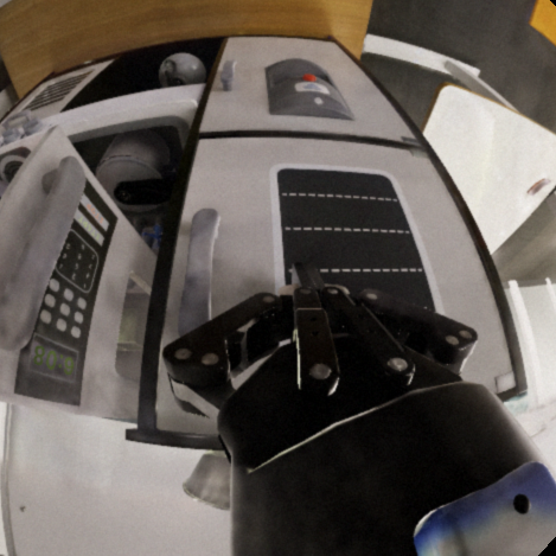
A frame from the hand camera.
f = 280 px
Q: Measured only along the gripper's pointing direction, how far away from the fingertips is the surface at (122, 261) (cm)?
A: About 2.4 centimeters.
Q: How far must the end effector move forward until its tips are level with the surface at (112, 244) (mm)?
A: Something like 17 millimeters.
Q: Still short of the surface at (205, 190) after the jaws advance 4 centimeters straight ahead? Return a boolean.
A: True
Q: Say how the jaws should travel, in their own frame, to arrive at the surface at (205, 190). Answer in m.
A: Go 0.071 meters to the left, 0.045 meters up and 0.087 meters forward.
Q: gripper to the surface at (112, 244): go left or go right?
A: Left, I think.
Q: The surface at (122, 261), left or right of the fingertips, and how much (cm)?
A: My estimate is 12.8 centimeters to the left.
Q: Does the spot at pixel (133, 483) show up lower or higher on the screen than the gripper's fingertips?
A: The spot at pixel (133, 483) is lower in the frame.
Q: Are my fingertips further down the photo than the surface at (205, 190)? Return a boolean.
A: True.
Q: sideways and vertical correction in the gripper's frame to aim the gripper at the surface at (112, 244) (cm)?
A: The sideways and vertical offset from the gripper's axis to the surface at (112, 244) is 13.1 centimeters to the left and 1.9 centimeters up.
